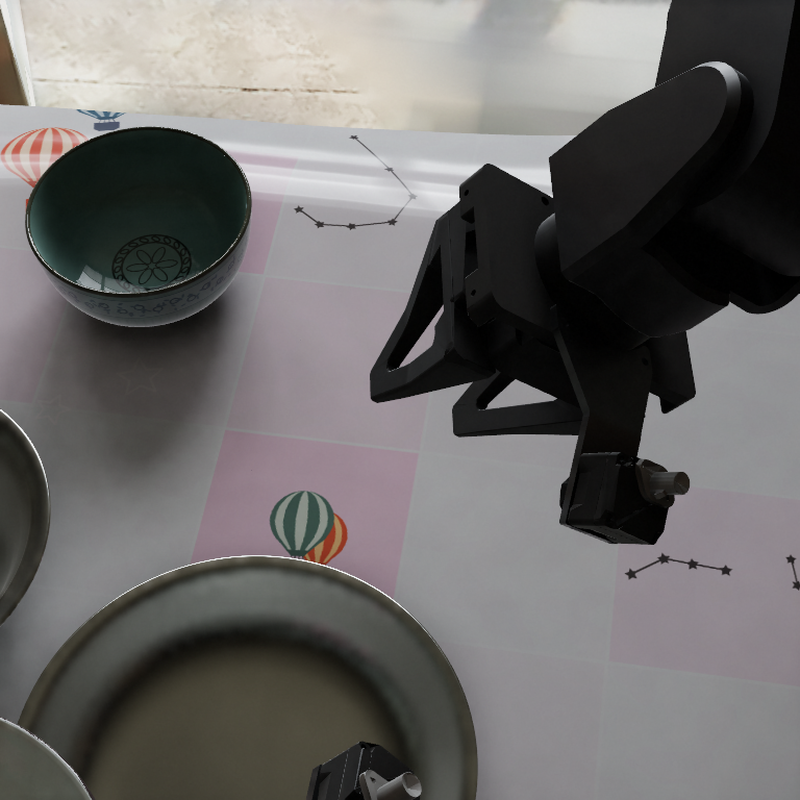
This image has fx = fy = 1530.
width across the green ceramic bowl at column 127, row 233 (centimetres) ... 11.1
